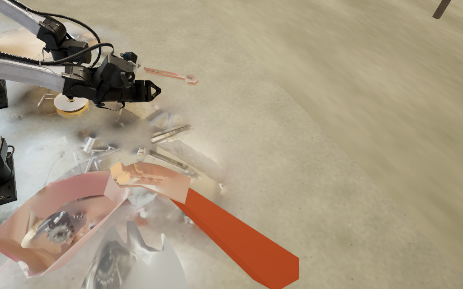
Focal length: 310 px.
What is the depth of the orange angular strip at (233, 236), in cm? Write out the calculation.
Physical span ≈ 60.1 cm
Endpoints: (129, 164), (296, 280)
Apparent span = √((296 − 129)² + (280 − 164)²) = 203 px
Depth = focal length × physical span / apparent span = 310 × 60.1 / 203 = 91.8 cm
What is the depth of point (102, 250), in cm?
81.0
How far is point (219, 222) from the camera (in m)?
0.898
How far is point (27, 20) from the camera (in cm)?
97.9
